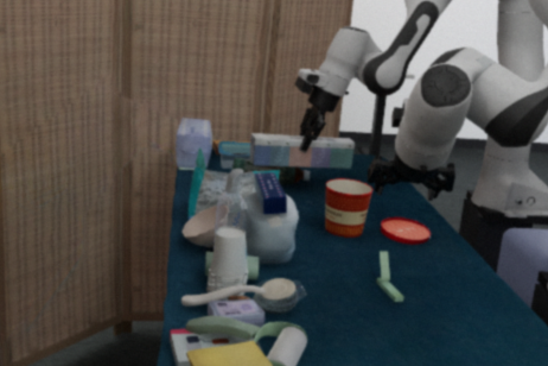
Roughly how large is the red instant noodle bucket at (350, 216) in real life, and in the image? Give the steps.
Physical size ≈ 14.5 cm
Edges: (337, 235), (351, 179)
Apparent size = √((351 - 337)² + (235 - 179)²) = 58 px
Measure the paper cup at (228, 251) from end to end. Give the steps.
Physical size ≈ 10.0 cm
Edges: (228, 226), (228, 280)
Apparent size = 280 - 226 = 54 px
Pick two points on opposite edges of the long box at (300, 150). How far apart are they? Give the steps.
Physical size ≈ 27.4 cm
Edges: (250, 149), (353, 152)
Apparent size = √((353 - 250)² + (152 - 149)²) = 103 px
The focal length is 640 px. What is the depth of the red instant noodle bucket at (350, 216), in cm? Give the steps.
Distance from the camera = focal length · physical size / apparent size = 640 · 14.5 / 58 = 160.0 cm
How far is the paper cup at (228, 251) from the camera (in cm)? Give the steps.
Distance from the camera = focal length · physical size / apparent size = 640 · 10.0 / 54 = 118.5 cm
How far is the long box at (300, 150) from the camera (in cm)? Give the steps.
Distance from the camera = focal length · physical size / apparent size = 640 · 27.4 / 103 = 170.3 cm
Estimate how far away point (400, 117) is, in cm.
109.2
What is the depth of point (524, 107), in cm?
92.0
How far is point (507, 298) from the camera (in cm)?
126.6
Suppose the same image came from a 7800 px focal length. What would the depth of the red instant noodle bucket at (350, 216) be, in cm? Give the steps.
Distance from the camera = focal length · physical size / apparent size = 7800 · 14.5 / 58 = 1950.0 cm
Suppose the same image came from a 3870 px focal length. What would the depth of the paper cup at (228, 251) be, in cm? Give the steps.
Distance from the camera = focal length · physical size / apparent size = 3870 · 10.0 / 54 = 716.7 cm
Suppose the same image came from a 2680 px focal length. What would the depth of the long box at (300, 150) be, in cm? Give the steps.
Distance from the camera = focal length · physical size / apparent size = 2680 · 27.4 / 103 = 712.9 cm
